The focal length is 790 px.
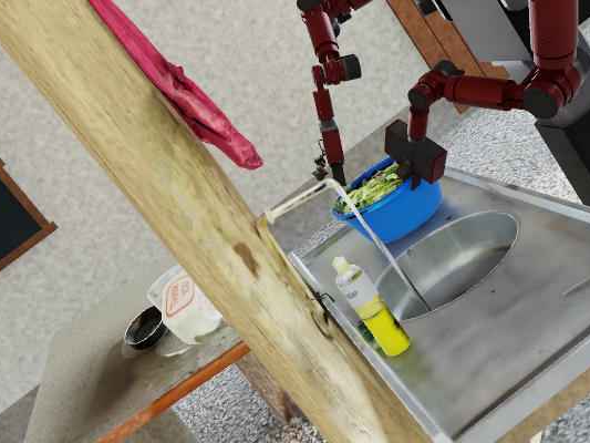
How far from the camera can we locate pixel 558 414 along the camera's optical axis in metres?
1.23

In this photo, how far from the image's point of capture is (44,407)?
269.4 cm

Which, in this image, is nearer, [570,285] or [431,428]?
[431,428]

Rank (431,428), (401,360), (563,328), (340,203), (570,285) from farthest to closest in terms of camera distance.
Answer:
(340,203) → (401,360) → (570,285) → (563,328) → (431,428)

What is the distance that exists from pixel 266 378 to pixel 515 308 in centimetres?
183.5

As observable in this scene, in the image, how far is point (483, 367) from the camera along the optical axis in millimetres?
1312

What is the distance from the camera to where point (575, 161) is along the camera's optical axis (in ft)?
6.11

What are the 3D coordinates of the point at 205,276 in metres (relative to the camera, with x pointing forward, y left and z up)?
(1.702, 0.194, -0.118)

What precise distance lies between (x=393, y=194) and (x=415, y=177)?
0.222 ft

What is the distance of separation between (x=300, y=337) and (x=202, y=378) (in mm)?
555

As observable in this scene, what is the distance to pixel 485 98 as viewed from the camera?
63.35 inches

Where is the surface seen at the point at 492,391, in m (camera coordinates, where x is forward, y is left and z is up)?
(1.242, -0.309, -0.267)

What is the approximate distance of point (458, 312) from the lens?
4.959 feet

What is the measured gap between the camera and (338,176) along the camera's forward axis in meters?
2.04

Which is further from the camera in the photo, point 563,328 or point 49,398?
point 49,398

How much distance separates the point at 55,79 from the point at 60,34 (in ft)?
0.29

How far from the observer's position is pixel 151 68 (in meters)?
1.64
